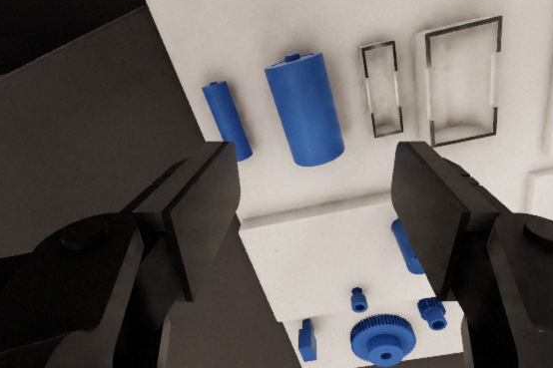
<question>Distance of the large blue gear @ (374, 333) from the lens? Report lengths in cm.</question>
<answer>Maybe 25.4 centimeters.</answer>
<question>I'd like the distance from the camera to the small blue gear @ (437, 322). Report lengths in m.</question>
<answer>It's roughly 0.240 meters from the lens.</answer>
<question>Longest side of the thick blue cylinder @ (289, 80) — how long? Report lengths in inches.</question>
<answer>Around 2.4 inches long.</answer>
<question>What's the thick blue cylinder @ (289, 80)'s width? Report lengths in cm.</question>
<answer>Around 3.2 centimeters, I'd say.</answer>
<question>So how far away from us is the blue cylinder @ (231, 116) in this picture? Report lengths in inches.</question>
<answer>The depth is 6.4 inches.</answer>
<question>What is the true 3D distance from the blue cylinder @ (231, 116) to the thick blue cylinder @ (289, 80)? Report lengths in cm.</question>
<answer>4.9 centimeters or so.</answer>
